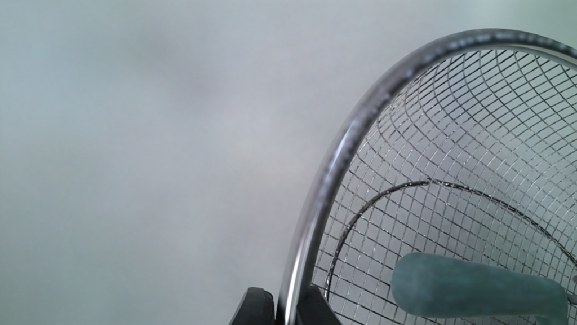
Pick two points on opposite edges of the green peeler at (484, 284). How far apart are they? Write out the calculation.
Real size ≈ 2.2 cm
Opposite edges: (480, 317), (487, 264)
Size in the image = √((487 - 480)² + (317 - 264)²) = 53 px
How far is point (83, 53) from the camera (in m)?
0.191
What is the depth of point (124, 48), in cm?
19.9
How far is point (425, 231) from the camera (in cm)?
27.5
